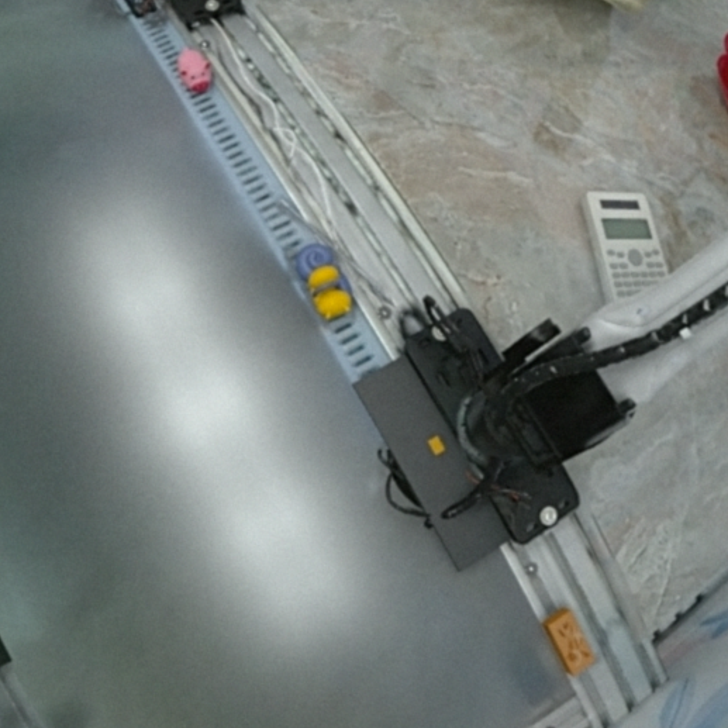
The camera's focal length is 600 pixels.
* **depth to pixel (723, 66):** 60.2 cm.
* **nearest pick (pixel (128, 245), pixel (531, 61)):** Pixel (128, 245).
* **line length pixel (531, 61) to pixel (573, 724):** 68.4 cm.
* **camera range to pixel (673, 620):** 50.2 cm.
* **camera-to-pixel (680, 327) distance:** 30.2 cm.
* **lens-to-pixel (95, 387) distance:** 47.0 cm.
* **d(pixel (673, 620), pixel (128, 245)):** 63.2 cm.
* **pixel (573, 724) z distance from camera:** 46.4 cm.
